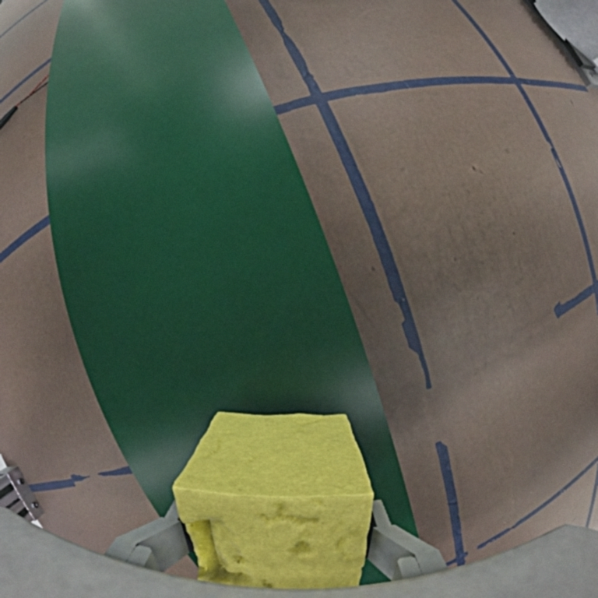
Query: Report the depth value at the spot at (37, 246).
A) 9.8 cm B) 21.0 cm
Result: B)
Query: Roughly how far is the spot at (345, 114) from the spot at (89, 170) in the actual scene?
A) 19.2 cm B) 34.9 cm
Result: A)
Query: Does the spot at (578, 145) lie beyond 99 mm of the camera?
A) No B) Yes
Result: B)
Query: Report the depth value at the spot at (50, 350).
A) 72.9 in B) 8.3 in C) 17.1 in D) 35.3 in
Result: B)
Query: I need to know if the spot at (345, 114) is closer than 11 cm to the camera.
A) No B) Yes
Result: A)
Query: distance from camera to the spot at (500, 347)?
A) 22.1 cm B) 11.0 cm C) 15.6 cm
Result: A)
